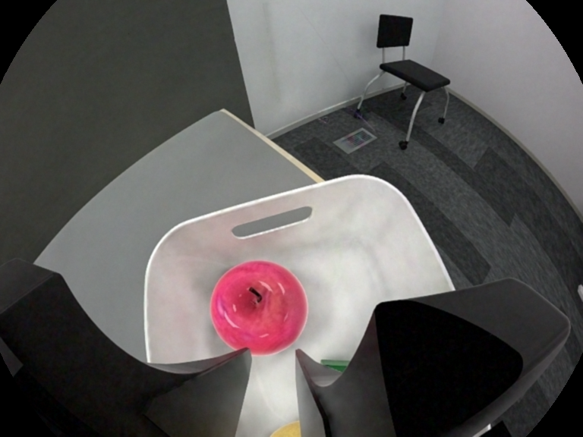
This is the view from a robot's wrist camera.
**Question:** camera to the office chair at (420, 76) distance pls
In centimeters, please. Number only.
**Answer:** 112.8

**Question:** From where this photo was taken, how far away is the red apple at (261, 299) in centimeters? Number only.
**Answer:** 15.4

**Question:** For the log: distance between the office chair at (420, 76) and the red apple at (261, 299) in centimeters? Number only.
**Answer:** 170.2

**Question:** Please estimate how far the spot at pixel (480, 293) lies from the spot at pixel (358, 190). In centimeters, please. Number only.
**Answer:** 17.2

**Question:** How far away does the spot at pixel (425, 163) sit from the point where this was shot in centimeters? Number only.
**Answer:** 132.8

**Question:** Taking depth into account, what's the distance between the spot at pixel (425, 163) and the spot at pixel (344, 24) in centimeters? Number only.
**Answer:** 113.0

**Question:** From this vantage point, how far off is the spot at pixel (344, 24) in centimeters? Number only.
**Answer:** 106.3

